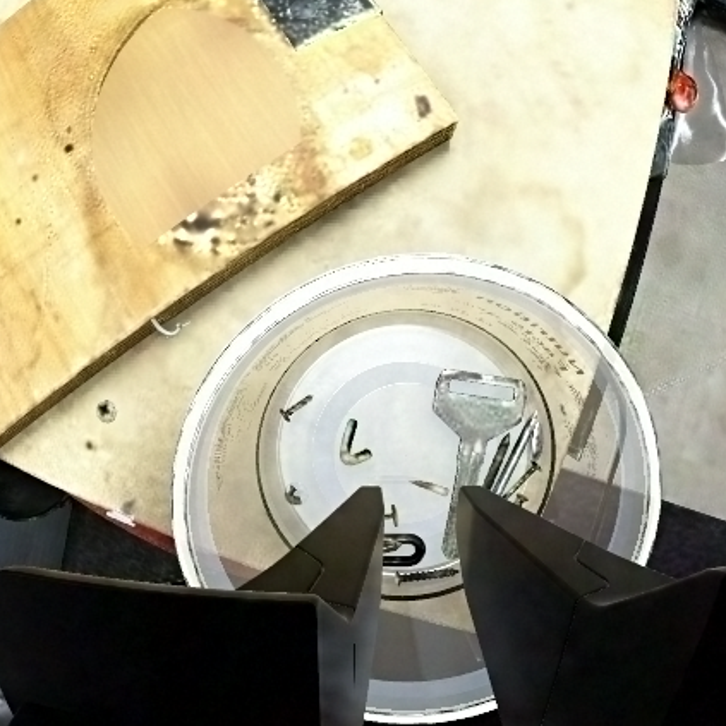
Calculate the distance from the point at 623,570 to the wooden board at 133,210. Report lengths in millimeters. 163
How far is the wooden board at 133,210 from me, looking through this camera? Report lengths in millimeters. 163
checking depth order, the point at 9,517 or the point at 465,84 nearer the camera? point at 465,84
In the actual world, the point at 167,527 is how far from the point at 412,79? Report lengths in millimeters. 174
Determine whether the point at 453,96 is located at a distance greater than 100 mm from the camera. yes
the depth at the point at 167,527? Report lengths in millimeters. 190
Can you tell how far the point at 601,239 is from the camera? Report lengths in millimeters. 182
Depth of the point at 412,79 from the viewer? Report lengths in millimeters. 161
